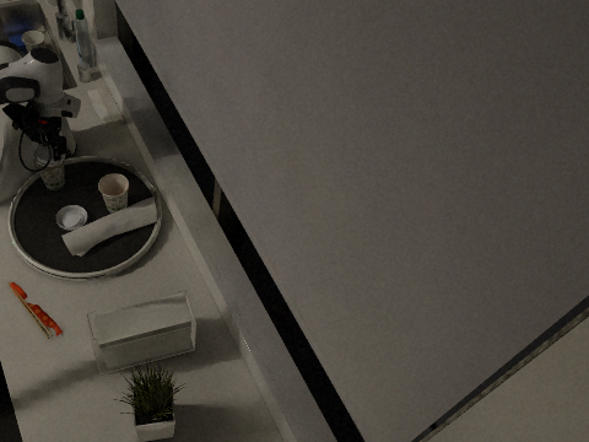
Question: How far apart, point to point, are the clear box seen at (111, 364) and the spot at pixel (228, 189) in feet?
Answer: 1.8 ft

Question: Depth estimate for the green potted plant seen at (152, 408), please. [feet]
Answer: 4.4 ft

Question: How far away from the viewer does the white paper towel sheet seen at (145, 216) sit in feet?
Answer: 5.9 ft

Question: Measure the straight-line distance from the spot at pixel (275, 97) to the green potted plant seen at (152, 408). [feet]
Answer: 2.5 ft

Question: How far is the spot at pixel (560, 276) away from the white paper towel sheet seen at (145, 216) in feet?
Answer: 4.5 ft

Question: So how far away from us is the folded paper towels seen at (139, 318) in this picture in feet?
Answer: 4.8 ft

Question: is the spot at pixel (109, 146) more distant from the lens than the clear box seen at (111, 364)
Answer: Yes

Question: How far does the folded paper towels seen at (139, 318) sit from the spot at pixel (109, 146) in feet?
Answer: 2.5 ft

